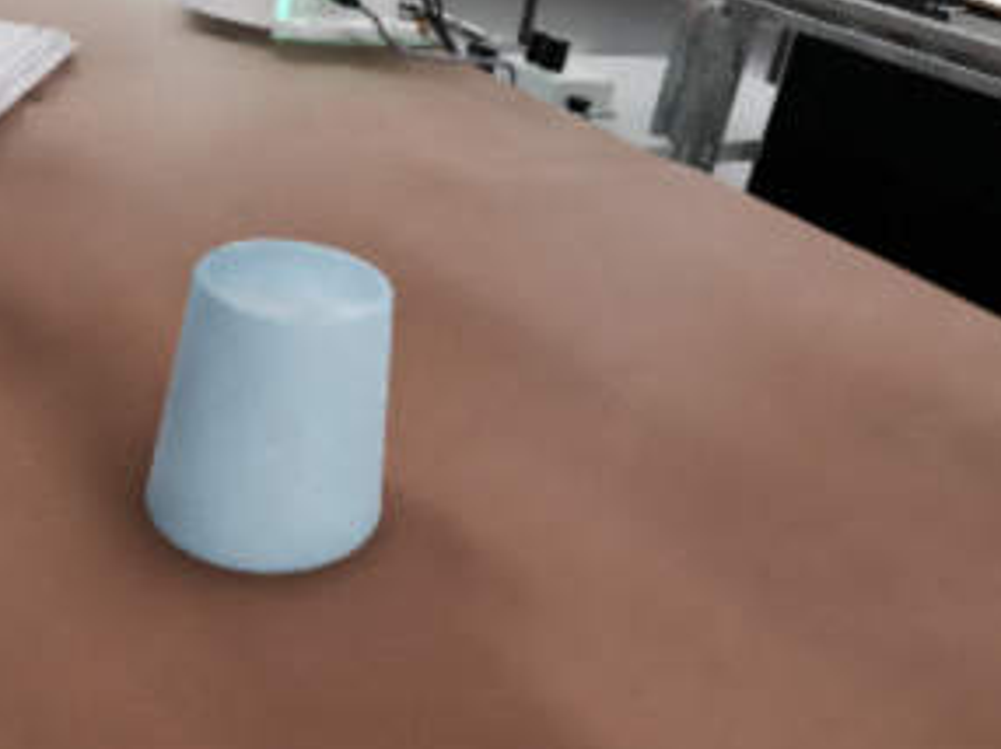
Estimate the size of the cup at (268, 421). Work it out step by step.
Actual size ~ 10.2 cm
Endpoints: (259, 573), (280, 242)
Apparent size = sqrt((280 - 259)**2 + (573 - 242)**2) = 332 px
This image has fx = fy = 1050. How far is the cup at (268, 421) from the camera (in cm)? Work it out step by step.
Depth = focal length * actual size / apparent size = 1050 * 10.2 / 332 = 32.3 cm
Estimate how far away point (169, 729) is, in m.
0.258
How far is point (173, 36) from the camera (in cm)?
86.2
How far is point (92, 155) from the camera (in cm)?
58.8
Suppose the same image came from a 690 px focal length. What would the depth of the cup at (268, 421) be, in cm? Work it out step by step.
Depth = focal length * actual size / apparent size = 690 * 10.2 / 332 = 21.2 cm
